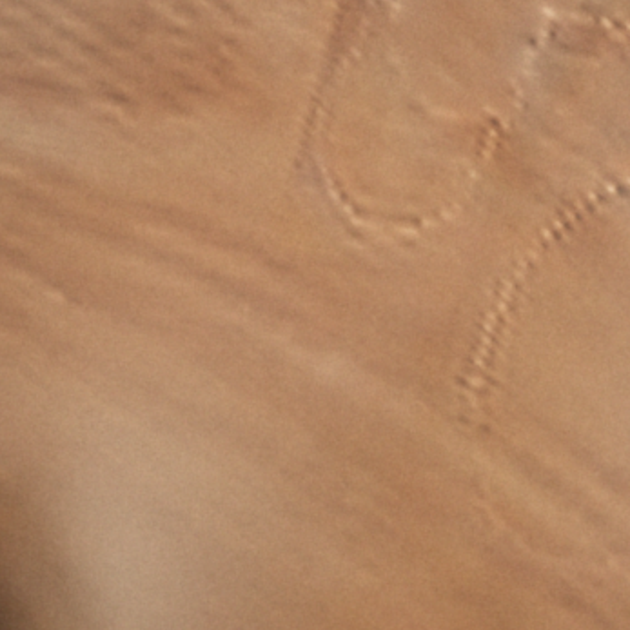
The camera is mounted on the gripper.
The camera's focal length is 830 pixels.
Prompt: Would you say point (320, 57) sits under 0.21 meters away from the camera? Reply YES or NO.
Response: YES

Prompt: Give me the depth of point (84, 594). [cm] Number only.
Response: 13.4

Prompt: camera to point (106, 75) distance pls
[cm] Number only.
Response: 13.7

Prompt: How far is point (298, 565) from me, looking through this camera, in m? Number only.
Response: 0.131

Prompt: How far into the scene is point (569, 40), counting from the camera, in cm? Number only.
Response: 13.0

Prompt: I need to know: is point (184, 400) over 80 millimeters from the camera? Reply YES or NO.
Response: YES

